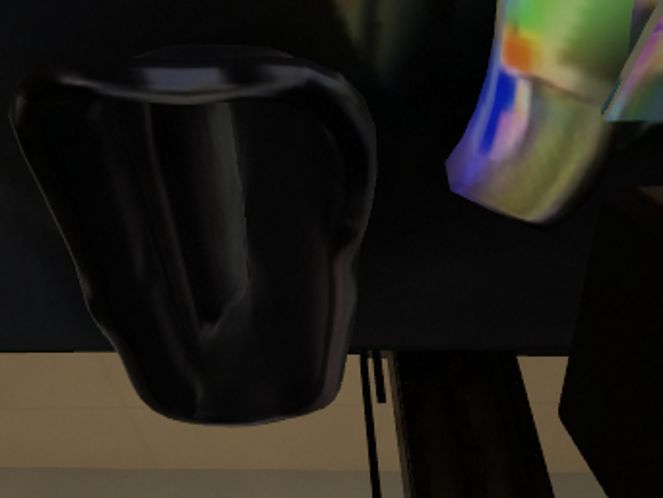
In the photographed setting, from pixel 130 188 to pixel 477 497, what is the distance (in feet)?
1.99

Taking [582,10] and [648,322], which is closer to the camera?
[648,322]

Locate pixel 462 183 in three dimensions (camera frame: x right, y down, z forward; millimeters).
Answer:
(22, -11, 111)

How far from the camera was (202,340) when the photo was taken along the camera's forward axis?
167 millimetres

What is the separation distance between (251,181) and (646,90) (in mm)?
75

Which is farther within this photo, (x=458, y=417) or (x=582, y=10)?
(x=458, y=417)

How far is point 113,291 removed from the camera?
0.396ft

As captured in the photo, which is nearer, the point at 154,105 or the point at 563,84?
the point at 563,84

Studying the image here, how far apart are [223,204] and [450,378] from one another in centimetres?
61.9

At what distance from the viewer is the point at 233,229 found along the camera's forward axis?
14.4 centimetres

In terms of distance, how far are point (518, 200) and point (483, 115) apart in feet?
0.05

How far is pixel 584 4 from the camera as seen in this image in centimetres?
8.1

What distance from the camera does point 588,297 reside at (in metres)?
0.06

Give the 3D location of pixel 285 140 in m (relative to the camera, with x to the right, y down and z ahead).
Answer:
(-0.009, -0.021, 0.120)

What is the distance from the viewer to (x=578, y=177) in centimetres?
10.0

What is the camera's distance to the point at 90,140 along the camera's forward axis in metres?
0.10

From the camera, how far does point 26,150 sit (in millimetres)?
90
